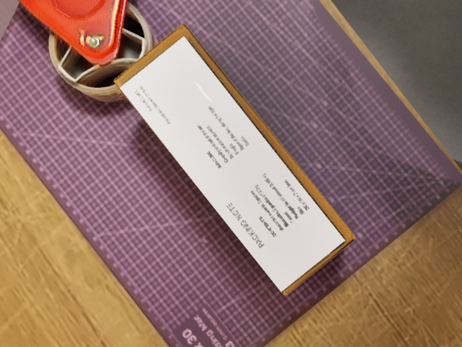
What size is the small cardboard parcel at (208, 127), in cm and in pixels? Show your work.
True size: about 20.2 cm
Edge pixels: (148, 51), (320, 267)
Size in the image = sqrt((320 - 148)^2 + (267 - 51)^2) = 276 px
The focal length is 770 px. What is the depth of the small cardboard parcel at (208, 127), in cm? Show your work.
Depth = focal length * true size / size in the image = 770 * 20.2 / 276 = 56.4 cm
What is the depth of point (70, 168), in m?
0.70
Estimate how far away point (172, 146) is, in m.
0.56
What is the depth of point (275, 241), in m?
0.56
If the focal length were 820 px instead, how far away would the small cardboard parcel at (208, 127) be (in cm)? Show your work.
Depth = focal length * true size / size in the image = 820 * 20.2 / 276 = 60.0 cm
